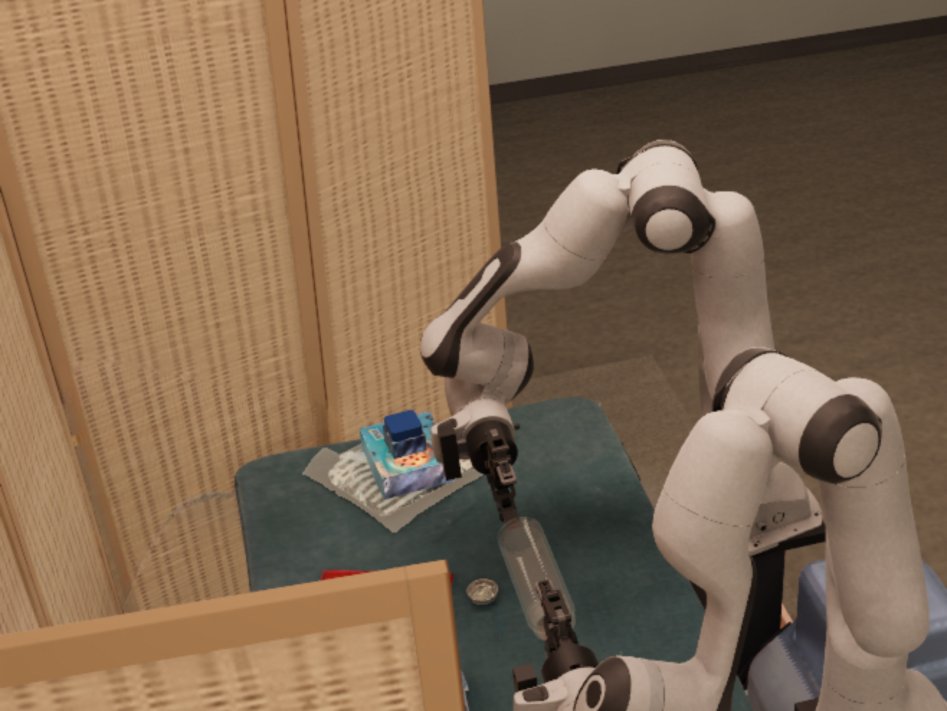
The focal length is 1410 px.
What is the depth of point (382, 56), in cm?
257.3
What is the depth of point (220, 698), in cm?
102.5
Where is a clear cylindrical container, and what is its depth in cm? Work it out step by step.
Pixel: (515, 536)
Endpoints: (513, 585), (558, 567)
Size in pixels = sqrt((558 - 513)**2 + (585 - 567)**2) = 48 px
Actual size ~ 6.6 cm
Depth = focal length * actual size / size in pixels = 1410 * 6.6 / 48 = 193.9 cm
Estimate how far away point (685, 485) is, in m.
1.583
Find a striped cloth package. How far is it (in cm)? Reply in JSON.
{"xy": [360, 484], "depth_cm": 255.8}
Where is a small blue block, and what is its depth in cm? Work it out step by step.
Pixel: (405, 428)
Endpoints: (398, 413), (409, 454)
Size in pixels = sqrt((409 - 398)**2 + (454 - 413)**2) = 42 px
Actual size ~ 7.9 cm
Depth = focal length * actual size / size in pixels = 1410 * 7.9 / 42 = 265.2 cm
